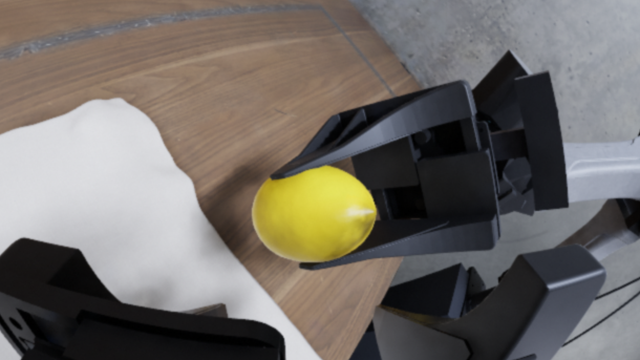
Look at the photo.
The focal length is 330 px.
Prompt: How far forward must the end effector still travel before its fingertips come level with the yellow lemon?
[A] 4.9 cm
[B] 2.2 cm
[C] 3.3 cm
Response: C

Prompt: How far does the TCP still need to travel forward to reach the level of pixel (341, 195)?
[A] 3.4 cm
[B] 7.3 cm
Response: A

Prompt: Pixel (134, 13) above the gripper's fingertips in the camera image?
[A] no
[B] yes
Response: B

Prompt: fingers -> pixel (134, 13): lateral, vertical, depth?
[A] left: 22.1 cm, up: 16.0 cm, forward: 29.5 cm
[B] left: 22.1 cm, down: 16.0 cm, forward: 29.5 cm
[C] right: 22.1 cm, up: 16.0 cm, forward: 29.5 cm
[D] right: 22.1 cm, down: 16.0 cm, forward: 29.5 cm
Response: A

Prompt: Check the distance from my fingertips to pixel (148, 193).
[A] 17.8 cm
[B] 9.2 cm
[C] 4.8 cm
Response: A

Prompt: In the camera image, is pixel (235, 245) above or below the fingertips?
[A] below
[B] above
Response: B

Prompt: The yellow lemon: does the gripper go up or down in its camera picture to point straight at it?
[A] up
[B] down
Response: A

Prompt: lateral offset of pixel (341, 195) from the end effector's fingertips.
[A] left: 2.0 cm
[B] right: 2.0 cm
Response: B

